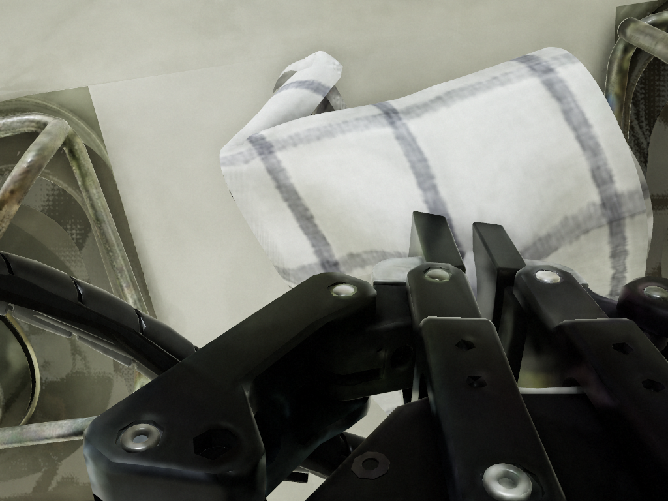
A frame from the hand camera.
**If I'm looking through this camera, how far away is the grate @ (98, 209), in cm?**
23.8

**Not the pixel distance, the real one: how far is the surface at (336, 30) from the grate @ (98, 209), in cm?**
10.3

**How far off is the surface at (121, 342) from the surface at (486, 23), in cm?**
16.2

**What depth does the camera see the surface at (20, 409) at, in cm?**
29.2

**Could you figure out which of the surface at (121, 342) and the surface at (486, 23) is farther away?**
surface at (486, 23)

